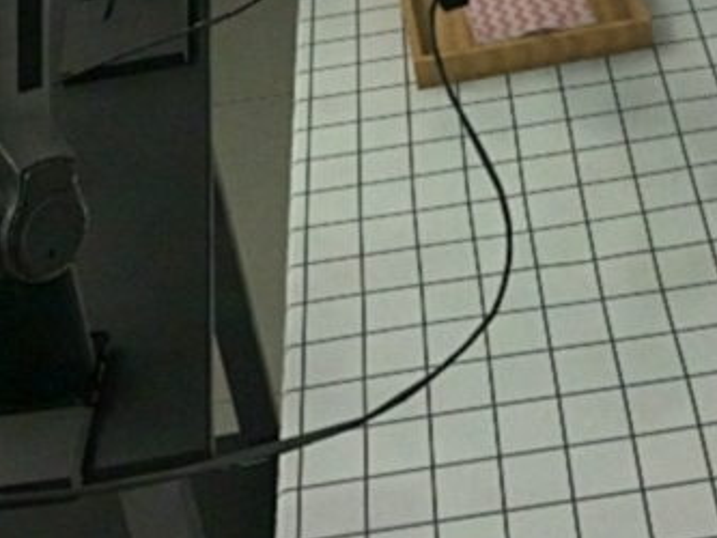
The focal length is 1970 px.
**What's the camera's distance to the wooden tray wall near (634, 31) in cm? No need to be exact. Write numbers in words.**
one hundred fifty-three centimetres

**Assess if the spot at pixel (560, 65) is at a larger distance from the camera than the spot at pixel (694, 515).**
yes

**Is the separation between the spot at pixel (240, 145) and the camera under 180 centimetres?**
no

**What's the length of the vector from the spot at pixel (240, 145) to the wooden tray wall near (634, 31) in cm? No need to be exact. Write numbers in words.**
one hundred fifty-nine centimetres

